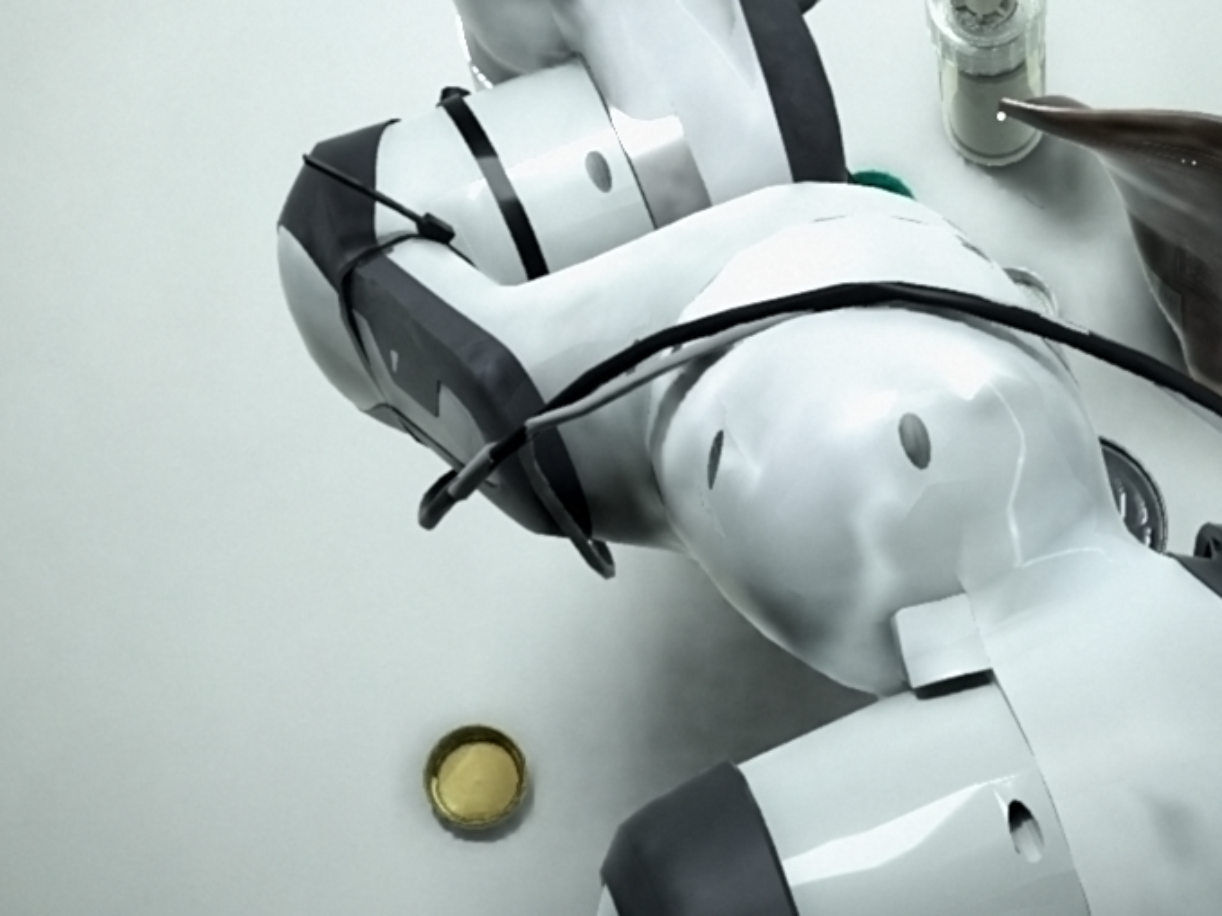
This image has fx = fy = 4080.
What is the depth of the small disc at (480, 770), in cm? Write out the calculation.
Actual size ≈ 4.0 cm
Edges: (439, 813), (512, 739)
Size in the image = √((512 − 439)² + (813 − 739)²) = 104 px
Depth = focal length × actual size / size in the image = 4080 × 4.0 / 104 = 156.9 cm
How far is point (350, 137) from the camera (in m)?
1.29
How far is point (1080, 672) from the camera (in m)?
0.96
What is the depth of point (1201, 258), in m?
1.60
